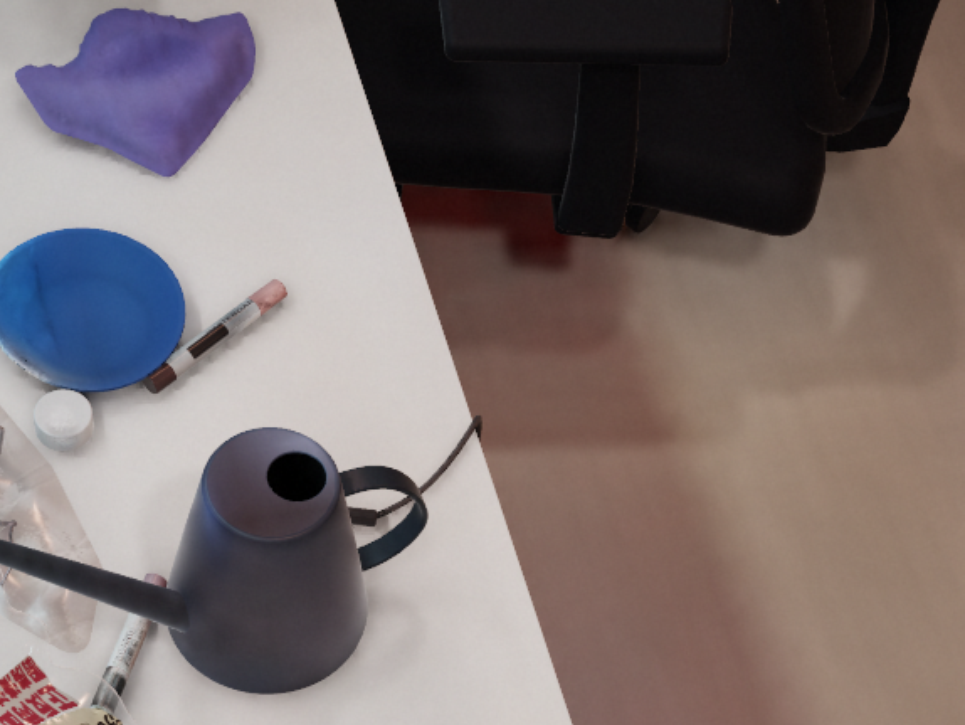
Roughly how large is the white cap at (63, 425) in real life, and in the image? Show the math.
Actual size ≈ 4.7 cm
Opposite edges: (63, 390), (63, 450)
Size in pixels = 450 − 390 = 60 px
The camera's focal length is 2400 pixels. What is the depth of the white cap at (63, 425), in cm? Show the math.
Depth = focal length × actual size ÷ size in pixels = 2400 × 4.7 ÷ 60 = 188.0 cm
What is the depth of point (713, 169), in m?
2.540
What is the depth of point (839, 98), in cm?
249.7
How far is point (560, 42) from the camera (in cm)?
229.5
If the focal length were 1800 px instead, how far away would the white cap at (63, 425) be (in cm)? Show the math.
Depth = focal length × actual size ÷ size in pixels = 1800 × 4.7 ÷ 60 = 141.0 cm
